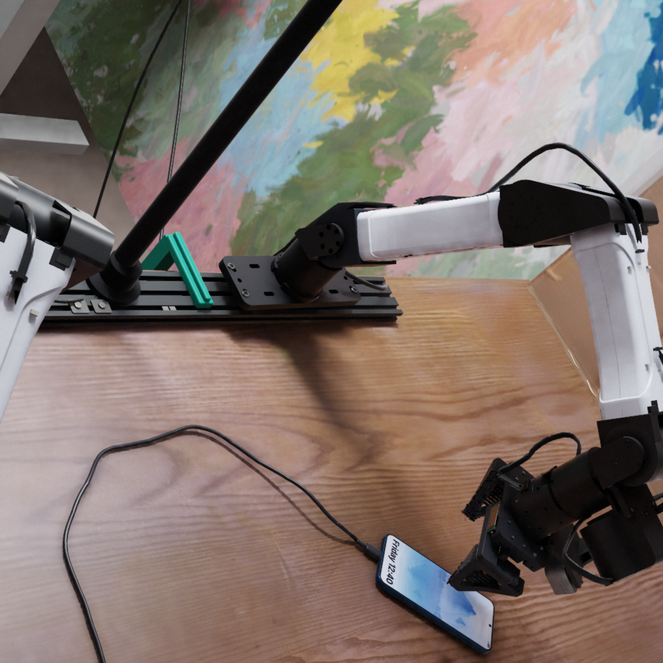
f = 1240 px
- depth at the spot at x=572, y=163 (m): 1.92
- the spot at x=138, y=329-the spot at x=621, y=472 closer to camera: spot at x=621, y=472
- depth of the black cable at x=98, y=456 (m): 1.19
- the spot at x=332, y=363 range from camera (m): 1.51
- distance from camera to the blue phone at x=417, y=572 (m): 1.36
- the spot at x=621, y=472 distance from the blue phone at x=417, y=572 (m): 0.30
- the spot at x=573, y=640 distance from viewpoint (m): 1.47
